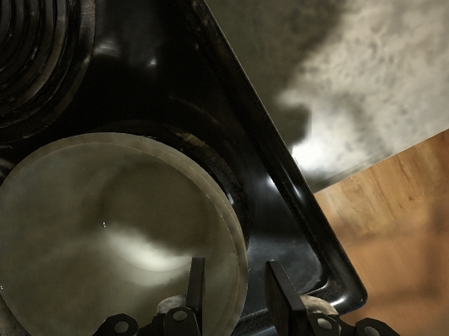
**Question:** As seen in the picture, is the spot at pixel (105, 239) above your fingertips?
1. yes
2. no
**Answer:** 1

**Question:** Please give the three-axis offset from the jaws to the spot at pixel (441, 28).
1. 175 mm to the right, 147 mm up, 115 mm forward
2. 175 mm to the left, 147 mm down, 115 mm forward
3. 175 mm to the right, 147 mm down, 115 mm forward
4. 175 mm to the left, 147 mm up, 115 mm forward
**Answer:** 1

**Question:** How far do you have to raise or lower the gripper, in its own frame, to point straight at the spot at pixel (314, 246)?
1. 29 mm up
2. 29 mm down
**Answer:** 2

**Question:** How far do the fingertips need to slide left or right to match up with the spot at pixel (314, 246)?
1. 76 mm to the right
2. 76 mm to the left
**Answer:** 1

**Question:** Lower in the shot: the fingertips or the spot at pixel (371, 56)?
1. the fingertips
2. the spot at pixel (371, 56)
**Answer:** 1

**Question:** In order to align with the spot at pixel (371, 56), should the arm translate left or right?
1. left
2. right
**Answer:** 2

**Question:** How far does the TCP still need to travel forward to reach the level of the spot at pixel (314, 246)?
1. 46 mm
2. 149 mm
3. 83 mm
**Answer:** 3

